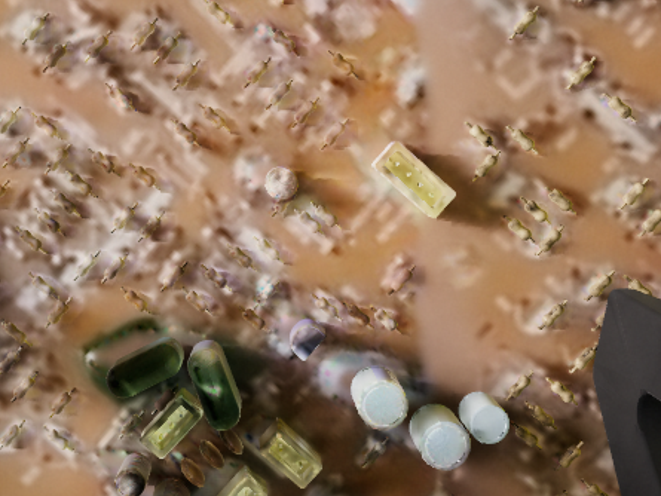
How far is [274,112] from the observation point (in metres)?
0.142

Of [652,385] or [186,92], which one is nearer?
[652,385]

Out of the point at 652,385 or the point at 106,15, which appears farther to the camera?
the point at 106,15

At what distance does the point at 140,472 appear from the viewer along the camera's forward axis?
138 millimetres

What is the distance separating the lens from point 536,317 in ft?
0.483

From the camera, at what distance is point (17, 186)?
141mm

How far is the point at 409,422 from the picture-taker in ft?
0.484

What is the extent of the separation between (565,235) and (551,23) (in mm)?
30

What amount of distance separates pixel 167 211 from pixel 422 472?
0.173 feet

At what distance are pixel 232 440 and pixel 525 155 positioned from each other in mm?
57

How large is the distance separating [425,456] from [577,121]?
51 mm

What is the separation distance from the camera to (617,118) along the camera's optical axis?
0.145 meters

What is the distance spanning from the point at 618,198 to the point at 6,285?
8.8 centimetres

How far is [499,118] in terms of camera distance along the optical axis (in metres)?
0.144

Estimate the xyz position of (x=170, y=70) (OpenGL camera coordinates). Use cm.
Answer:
(-2.3, 2.5, -14.1)

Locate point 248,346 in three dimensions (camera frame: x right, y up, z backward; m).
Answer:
(-0.012, -0.014, -0.145)

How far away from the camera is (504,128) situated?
144mm

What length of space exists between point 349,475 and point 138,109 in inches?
2.40

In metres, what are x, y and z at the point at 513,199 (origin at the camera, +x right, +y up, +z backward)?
(0.026, 0.007, -0.145)

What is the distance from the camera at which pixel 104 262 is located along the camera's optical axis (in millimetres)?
143
